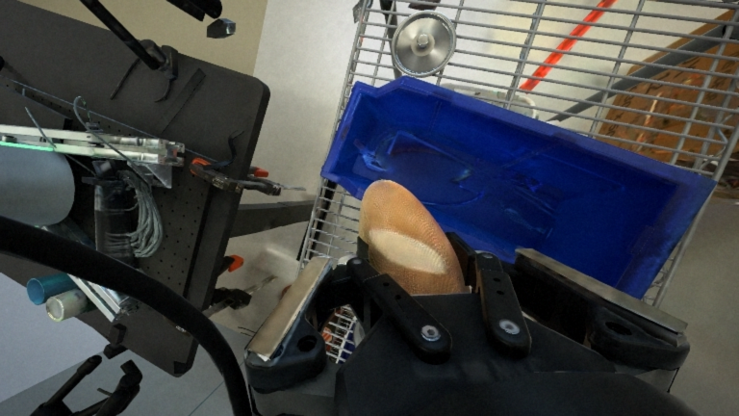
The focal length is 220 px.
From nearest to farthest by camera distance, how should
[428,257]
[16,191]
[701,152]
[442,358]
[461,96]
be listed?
1. [442,358]
2. [428,257]
3. [461,96]
4. [701,152]
5. [16,191]

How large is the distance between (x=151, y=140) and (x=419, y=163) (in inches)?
16.68

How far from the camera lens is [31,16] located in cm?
45.1

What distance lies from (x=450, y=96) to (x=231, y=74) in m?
0.368

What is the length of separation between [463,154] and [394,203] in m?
0.251

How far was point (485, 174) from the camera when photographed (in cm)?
33.9

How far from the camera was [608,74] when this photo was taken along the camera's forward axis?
0.997ft

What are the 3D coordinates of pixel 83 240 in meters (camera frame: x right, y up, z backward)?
(-0.561, -0.063, -0.435)

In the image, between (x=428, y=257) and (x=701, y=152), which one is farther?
(x=701, y=152)

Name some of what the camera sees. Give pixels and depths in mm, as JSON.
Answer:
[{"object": "silver pan lid", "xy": [414, 36], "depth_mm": 346}]

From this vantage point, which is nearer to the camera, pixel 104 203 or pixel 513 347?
pixel 513 347

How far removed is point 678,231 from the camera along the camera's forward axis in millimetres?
193

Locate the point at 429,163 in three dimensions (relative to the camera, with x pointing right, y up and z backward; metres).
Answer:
(0.096, 0.071, -0.354)

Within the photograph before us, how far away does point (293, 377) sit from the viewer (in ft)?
0.213

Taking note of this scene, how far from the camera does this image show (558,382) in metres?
0.035

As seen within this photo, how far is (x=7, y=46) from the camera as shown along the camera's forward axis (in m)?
0.470

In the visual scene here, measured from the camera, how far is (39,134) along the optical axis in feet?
1.285

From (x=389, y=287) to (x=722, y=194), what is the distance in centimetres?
120.2
